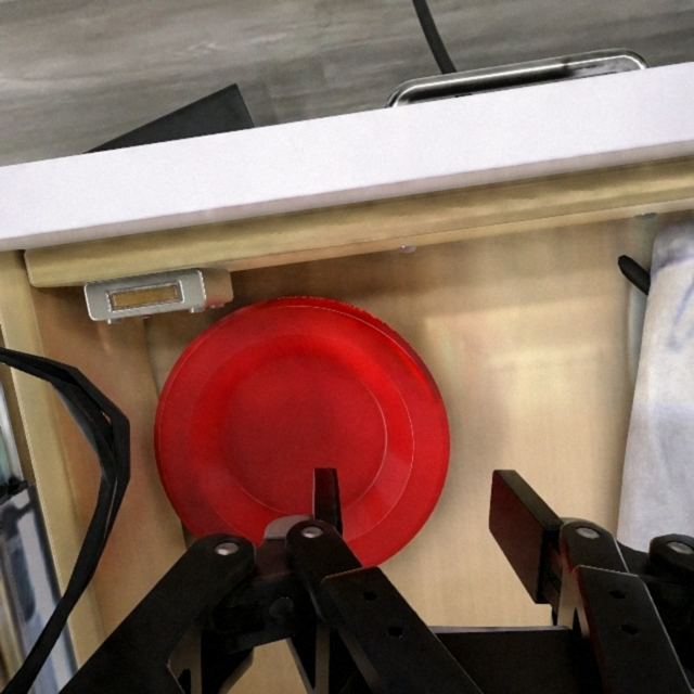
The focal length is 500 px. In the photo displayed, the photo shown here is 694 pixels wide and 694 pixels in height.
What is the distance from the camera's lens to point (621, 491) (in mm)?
237

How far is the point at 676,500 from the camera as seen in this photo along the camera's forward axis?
21.6 centimetres

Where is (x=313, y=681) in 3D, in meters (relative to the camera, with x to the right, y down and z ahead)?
(-0.007, 0.067, 0.100)

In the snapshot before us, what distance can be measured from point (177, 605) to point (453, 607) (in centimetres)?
20.7

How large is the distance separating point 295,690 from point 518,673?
0.235 meters

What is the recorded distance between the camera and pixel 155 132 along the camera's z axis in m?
0.825

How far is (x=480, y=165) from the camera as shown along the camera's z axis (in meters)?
0.130

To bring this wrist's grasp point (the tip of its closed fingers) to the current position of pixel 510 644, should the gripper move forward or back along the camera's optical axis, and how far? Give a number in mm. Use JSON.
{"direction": "back", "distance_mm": 80}

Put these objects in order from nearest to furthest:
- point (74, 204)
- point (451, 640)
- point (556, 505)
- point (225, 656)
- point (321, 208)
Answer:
1. point (451, 640)
2. point (225, 656)
3. point (74, 204)
4. point (321, 208)
5. point (556, 505)

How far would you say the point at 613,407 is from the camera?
0.238 metres

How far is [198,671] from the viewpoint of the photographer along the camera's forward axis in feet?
0.291

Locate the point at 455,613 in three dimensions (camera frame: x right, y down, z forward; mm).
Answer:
(56, 136, 256)

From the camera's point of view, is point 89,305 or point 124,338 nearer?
point 89,305

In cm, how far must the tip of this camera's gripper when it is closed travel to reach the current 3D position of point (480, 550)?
11.1

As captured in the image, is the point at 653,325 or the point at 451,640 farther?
the point at 653,325

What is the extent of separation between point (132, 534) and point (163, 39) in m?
0.956

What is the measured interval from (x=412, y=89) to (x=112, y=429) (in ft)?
0.580

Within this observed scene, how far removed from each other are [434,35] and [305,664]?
1.000 feet

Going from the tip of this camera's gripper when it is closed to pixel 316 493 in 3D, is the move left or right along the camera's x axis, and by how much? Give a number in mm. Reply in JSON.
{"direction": "left", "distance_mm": 30}

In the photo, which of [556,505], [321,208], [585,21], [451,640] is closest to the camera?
[451,640]

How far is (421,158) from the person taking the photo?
130 millimetres

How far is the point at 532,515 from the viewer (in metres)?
0.130

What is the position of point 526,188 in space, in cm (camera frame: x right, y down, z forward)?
(5.4, -4.8, 15.2)

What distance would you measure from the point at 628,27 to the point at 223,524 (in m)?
1.040

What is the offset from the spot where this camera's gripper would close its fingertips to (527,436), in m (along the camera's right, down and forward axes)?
(0.066, -0.005, 0.077)

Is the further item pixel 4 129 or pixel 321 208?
pixel 4 129

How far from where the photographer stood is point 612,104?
0.127 m
